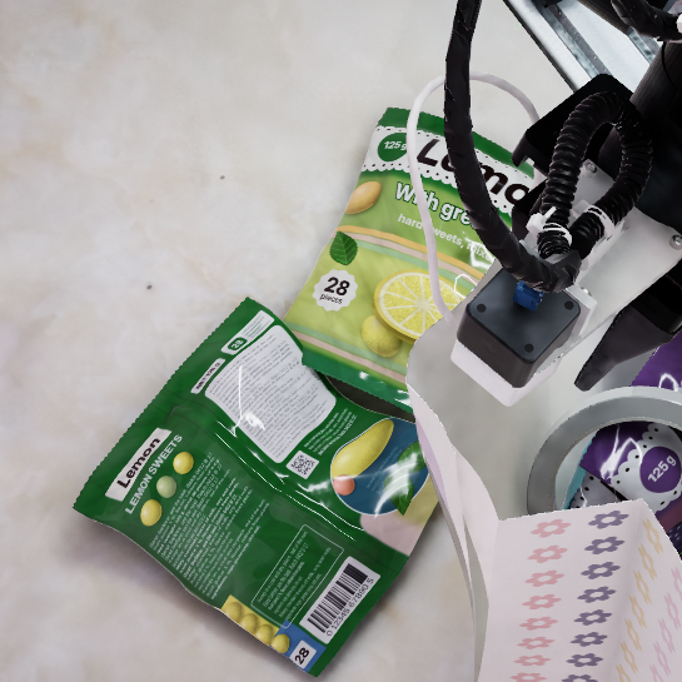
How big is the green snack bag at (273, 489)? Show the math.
Real span ≈ 15.0 cm
Opposite edges: (155, 396), (392, 583)
Apparent span = sqrt((392 - 155)^2 + (583 - 396)^2) = 302 px
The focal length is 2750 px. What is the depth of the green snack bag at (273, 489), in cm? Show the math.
Depth = focal length * real span / apparent span = 2750 * 15.0 / 302 = 136.6 cm
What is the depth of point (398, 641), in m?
1.323
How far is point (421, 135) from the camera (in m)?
1.405
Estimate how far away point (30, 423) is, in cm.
138.8
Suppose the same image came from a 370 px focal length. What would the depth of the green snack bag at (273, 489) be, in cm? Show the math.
Depth = focal length * real span / apparent span = 370 * 15.0 / 302 = 18.4 cm
